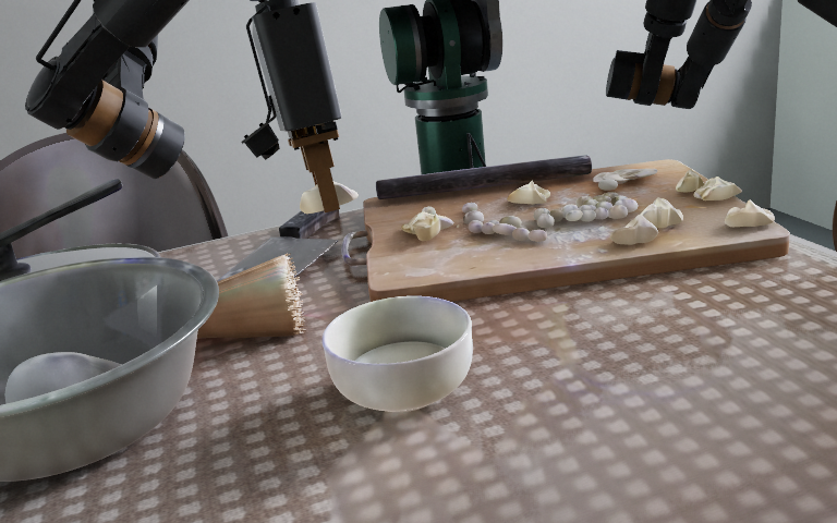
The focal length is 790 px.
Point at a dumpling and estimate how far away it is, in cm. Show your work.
Position in the image: (640, 224)
Edges: (619, 244), (651, 223)
Size in pixels = sqrt((651 - 619)^2 + (244 - 223)^2) = 38 px
Actual size: about 3.5 cm
Distance from the camera = focal length * actual size / size in pixels = 790 * 3.5 / 38 = 72.8 cm
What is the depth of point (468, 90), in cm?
111.6
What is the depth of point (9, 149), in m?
2.03
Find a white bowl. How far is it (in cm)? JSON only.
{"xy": [360, 342], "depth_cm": 61.1}
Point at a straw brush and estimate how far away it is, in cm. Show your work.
Position in the image: (269, 283)
Edges: (245, 270), (252, 337)
Size in pixels = sqrt((252 - 245)^2 + (337 - 270)^2) = 67 px
Actual size: about 6.0 cm
Distance from the camera = focal length * actual size / size in pixels = 790 * 6.0 / 67 = 70.7 cm
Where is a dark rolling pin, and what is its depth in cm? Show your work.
Position in the image: (401, 190)
Edges: (376, 190), (591, 164)
Size in pixels = sqrt((591 - 376)^2 + (190 - 164)^2) = 217 px
Actual size: about 26.3 cm
Distance from the camera = focal length * actual size / size in pixels = 790 * 26.3 / 217 = 95.7 cm
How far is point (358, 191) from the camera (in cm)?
237.1
